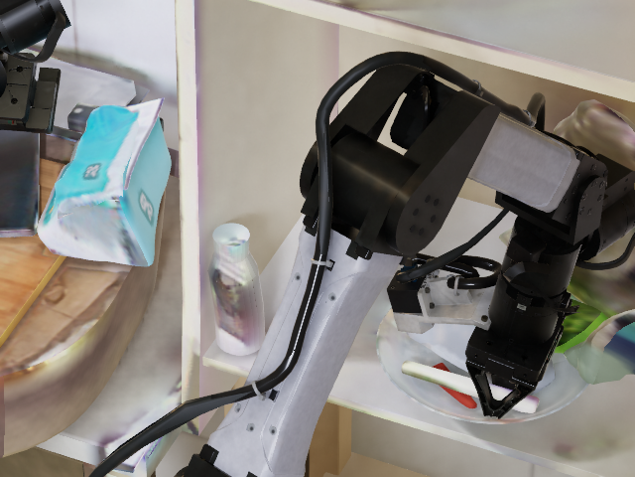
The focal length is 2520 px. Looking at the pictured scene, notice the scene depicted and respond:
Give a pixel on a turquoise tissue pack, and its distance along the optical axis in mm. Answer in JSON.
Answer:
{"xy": [102, 173], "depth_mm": 2209}

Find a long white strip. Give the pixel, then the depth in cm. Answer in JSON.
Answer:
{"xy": [463, 384], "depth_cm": 216.7}

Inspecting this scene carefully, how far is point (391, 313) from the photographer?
7.299 ft

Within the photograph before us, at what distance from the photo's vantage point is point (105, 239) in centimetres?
222.8

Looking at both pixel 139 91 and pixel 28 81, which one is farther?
pixel 139 91

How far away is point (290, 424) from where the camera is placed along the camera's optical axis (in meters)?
1.800

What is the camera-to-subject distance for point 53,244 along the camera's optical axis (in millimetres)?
2246

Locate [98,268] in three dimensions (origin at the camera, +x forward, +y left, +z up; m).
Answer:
(2.258, 0.196, -0.027)

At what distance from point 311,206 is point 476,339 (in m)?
0.336

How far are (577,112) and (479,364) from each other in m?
0.242

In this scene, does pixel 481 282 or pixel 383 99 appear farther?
pixel 481 282

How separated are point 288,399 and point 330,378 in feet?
0.134

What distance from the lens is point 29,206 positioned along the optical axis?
2.292 m

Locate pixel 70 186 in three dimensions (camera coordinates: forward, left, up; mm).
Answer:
(2218, 217, 46)

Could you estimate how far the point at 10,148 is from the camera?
2.357 meters

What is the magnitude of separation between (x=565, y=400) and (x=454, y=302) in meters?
0.130

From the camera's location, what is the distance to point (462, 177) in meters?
1.794

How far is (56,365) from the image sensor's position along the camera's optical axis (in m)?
2.178

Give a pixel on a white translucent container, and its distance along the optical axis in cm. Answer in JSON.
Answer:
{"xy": [232, 317], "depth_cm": 220.2}

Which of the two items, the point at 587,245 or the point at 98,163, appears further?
the point at 98,163
